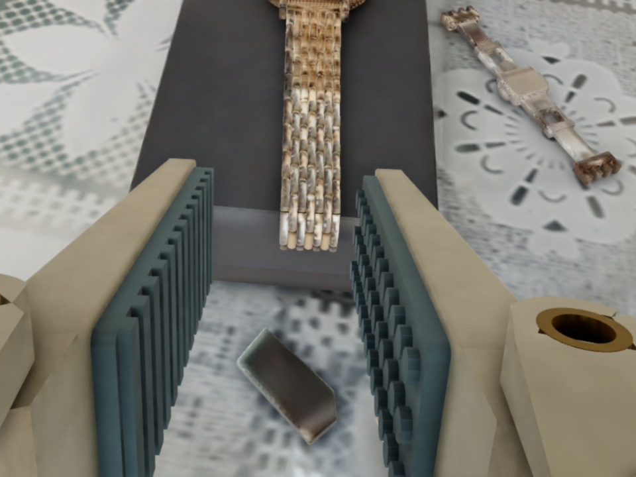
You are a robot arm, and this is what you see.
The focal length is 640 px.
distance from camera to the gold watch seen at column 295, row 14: 163 millimeters.
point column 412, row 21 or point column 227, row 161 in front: Point column 227, row 161.
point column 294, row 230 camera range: 132 millimeters.
